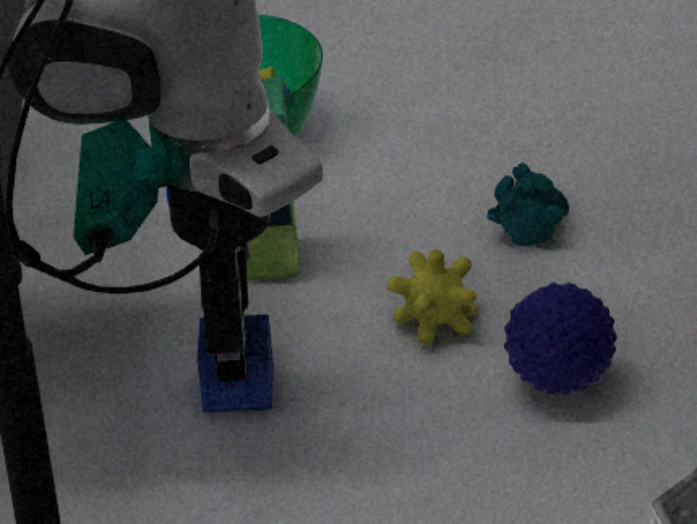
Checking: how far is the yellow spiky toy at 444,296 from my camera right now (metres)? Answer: 2.23
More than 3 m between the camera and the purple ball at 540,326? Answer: No
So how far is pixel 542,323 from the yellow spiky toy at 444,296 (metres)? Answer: 0.12
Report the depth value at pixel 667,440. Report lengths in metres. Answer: 2.14
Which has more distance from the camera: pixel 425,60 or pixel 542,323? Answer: pixel 425,60
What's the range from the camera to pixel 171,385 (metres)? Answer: 2.23
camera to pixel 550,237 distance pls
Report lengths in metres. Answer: 2.36
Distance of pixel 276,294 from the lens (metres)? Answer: 2.31
